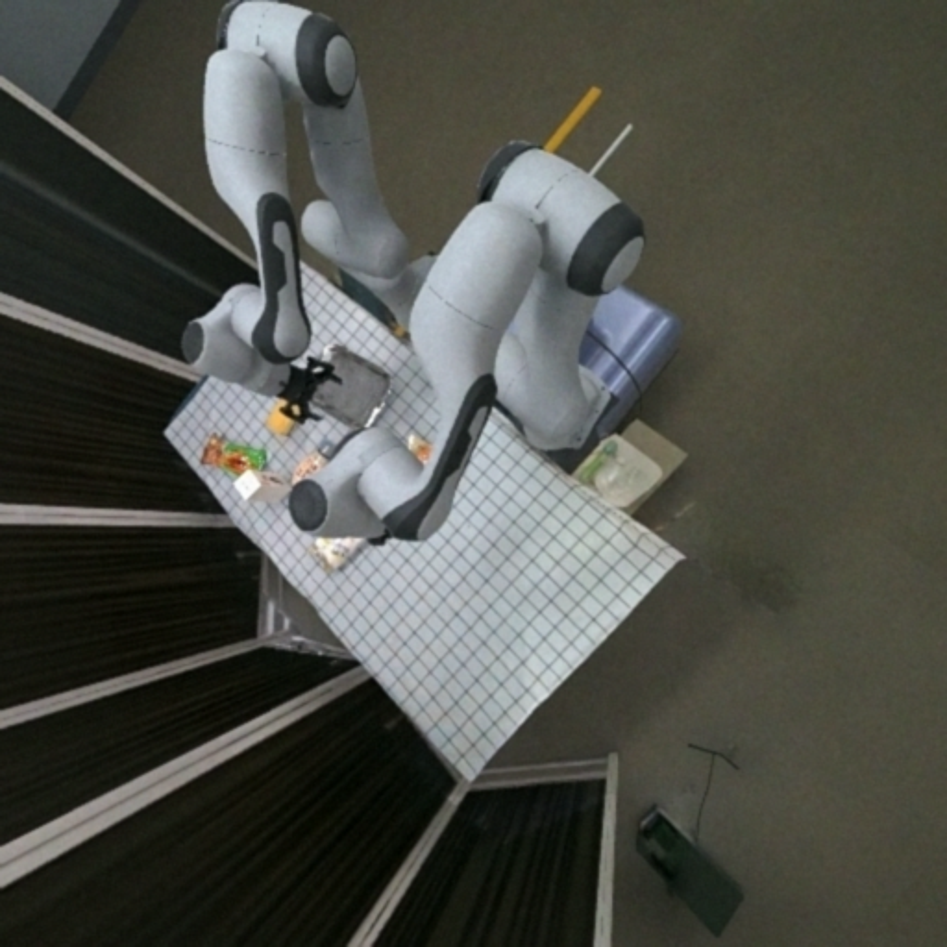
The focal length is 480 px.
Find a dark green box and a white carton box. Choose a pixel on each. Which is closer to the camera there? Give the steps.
Dark green box: pixel (707, 881), depth ≈ 156.7 cm
White carton box: pixel (246, 483), depth ≈ 129.1 cm
Depths: 129.1 < 156.7
Answer: white carton box
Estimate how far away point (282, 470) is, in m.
1.420
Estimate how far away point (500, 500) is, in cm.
121.4
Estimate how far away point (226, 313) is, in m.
0.825
